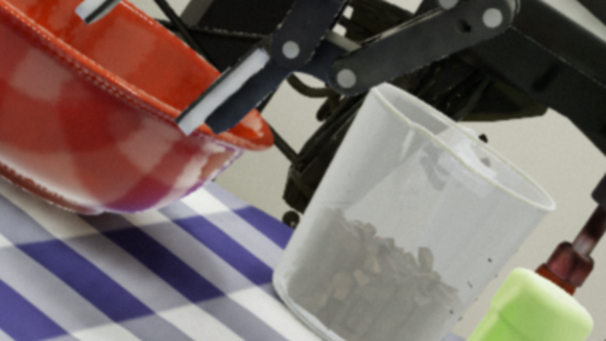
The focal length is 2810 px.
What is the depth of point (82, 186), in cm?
95.3
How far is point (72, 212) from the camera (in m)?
0.980
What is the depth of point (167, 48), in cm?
106.5
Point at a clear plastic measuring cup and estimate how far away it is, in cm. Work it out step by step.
Location: (418, 229)
Edges: (325, 174), (477, 298)
Span in pixels = sqrt((477 - 325)^2 + (298 - 174)^2) = 196 px
True span ≈ 7.3 cm
Distance = focal length * true span / span in pixels = 2810 * 7.3 / 196 = 104.7 cm
